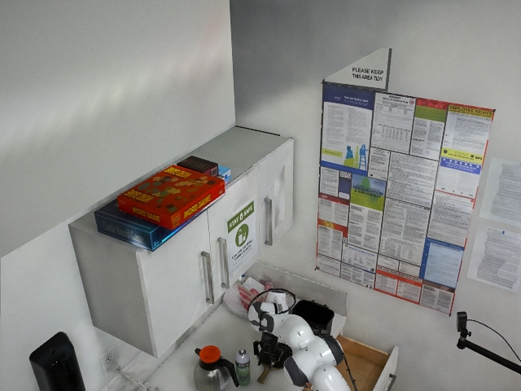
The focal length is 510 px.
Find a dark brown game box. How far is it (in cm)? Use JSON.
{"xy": [210, 165], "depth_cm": 179.0}
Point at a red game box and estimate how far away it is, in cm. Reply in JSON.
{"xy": [183, 195], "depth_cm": 160.6}
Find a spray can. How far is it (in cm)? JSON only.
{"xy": [240, 361], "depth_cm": 217.6}
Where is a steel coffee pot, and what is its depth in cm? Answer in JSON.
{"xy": [220, 375], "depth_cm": 217.0}
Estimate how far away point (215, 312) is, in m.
2.663
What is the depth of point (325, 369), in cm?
167.8
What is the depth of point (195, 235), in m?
1.795
